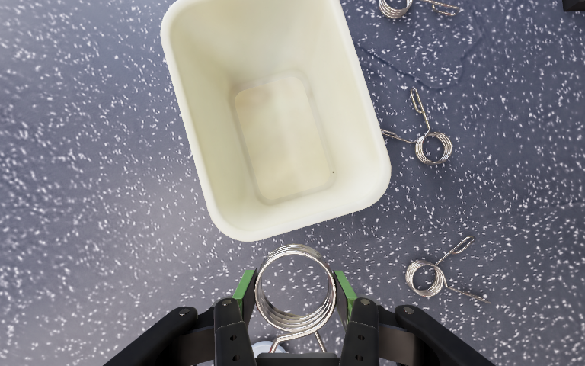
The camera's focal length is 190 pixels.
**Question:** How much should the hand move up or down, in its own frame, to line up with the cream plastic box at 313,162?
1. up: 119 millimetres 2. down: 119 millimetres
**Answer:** 1.

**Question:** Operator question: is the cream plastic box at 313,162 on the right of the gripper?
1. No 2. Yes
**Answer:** 2.

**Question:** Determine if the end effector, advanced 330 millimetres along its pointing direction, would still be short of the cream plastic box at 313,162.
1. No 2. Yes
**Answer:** 1.

